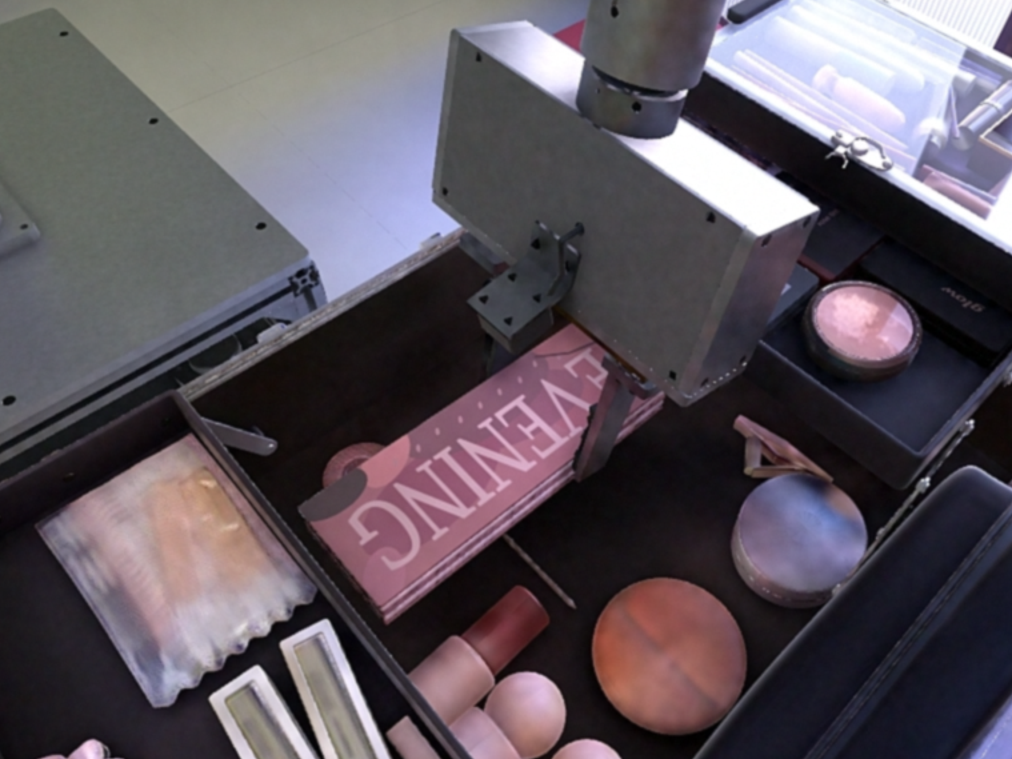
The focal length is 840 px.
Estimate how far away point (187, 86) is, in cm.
156.0
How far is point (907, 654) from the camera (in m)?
0.32
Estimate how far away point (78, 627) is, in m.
0.34
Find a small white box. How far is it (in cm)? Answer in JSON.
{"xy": [260, 706], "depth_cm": 31.1}
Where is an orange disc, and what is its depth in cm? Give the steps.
Location: (678, 658)
Edges: (612, 599), (726, 713)
Apparent size = √((726 - 612)² + (713 - 599)²) = 161 px
Actual size ≈ 8.0 cm
Depth = focal length · actual size / apparent size = 840 · 8.0 / 161 = 41.7 cm
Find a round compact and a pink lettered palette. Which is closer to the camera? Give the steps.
Round compact: at (782, 526), depth ≈ 46.7 cm
Pink lettered palette: at (407, 492), depth ≈ 39.9 cm
Compare the depths: 39.9 < 46.7
Answer: pink lettered palette
